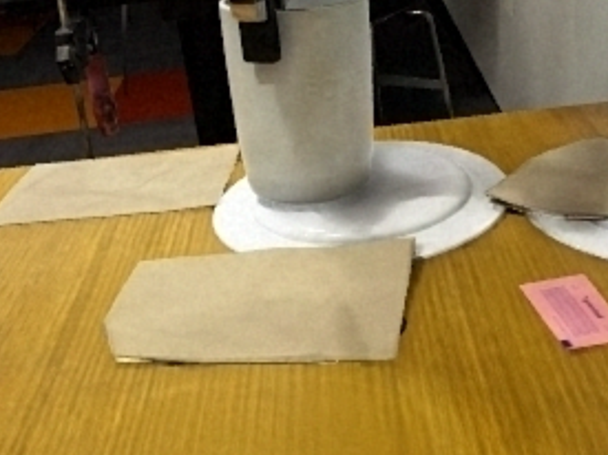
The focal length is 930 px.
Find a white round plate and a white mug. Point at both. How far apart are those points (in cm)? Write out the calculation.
White round plate: at (445, 193), depth ≈ 56.5 cm
White mug: at (328, 107), depth ≈ 53.9 cm
Difference in the image plane ≈ 8.7 cm
Depth difference = 56.5 - 53.9 = 2.6 cm
Total distance = sqrt(difference in the image plane^2 + depth difference^2) = sqrt(8.7^2 + 2.6^2) = 9.1 cm
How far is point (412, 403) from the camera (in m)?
0.398
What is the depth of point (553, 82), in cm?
210.5
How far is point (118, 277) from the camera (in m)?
0.532
